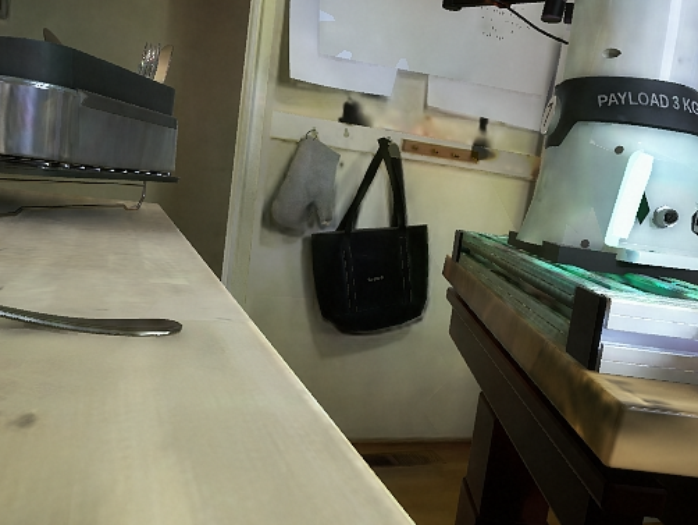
What is the direct line distance between the point at (608, 489) and the dark grey utensil holder at (121, 91)? 23.6 inches
what depth is the point at (566, 255) at 19.7 inches
Does the dark grey utensil holder at (121, 91) lie beyond 10 inches of the camera? yes
Which object, the point at (608, 489) or the point at (683, 49), has more distance to the camera? the point at (683, 49)
Which one is more in the foreground, the point at (320, 301) or the point at (473, 485)? the point at (473, 485)
